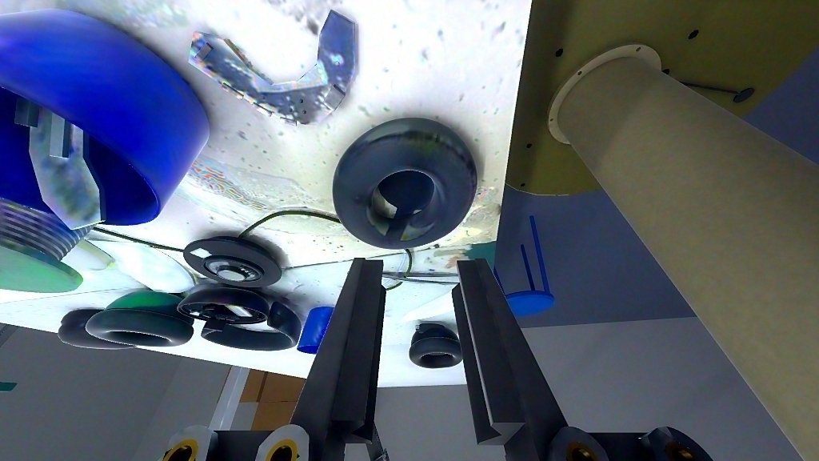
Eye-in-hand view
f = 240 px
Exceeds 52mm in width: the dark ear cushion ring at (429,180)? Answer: yes
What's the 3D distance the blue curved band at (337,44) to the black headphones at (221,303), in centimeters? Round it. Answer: Estimated: 27cm.
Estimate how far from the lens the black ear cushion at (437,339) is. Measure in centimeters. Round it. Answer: It's about 36cm away.
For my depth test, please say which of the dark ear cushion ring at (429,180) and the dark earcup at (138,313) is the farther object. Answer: The dark earcup, by depth.
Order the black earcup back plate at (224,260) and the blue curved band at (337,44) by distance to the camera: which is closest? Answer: The nearer one is the blue curved band.
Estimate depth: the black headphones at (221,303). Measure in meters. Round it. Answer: Looks like 0.24m.
